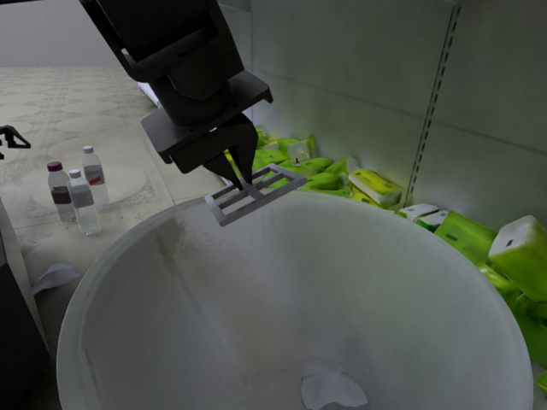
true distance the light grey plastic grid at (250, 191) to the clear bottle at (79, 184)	0.777 metres
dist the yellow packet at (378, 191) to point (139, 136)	1.528 metres
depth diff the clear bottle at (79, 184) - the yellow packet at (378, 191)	0.181 metres
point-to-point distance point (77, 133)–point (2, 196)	0.787 metres
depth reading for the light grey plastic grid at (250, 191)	0.310 metres
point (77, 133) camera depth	1.843 metres
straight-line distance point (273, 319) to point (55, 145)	1.643 metres
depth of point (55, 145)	1.656 metres
